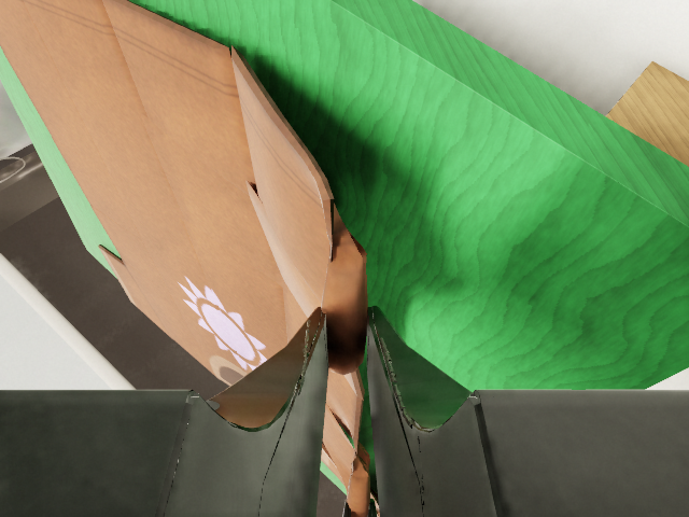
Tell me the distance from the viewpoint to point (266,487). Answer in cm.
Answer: 6.3 centimetres.
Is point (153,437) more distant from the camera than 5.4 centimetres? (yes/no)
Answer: No.
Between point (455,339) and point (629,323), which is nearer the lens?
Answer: Point (629,323).
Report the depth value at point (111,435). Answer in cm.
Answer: 3.5 centimetres.
